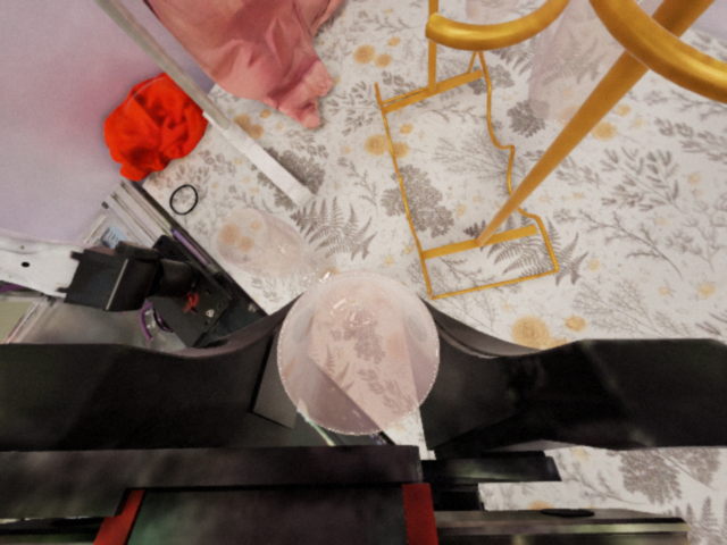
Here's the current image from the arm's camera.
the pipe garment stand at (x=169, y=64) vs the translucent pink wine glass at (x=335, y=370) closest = The translucent pink wine glass
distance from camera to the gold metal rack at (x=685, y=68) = 4.2cm
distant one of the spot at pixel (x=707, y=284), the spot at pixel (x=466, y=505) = The spot at pixel (x=707, y=284)
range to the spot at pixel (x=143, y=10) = 42.0cm
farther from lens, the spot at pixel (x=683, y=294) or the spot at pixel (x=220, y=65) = The spot at pixel (x=220, y=65)
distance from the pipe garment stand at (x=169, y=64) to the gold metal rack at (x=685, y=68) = 47.5cm
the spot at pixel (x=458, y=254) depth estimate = 36.5cm
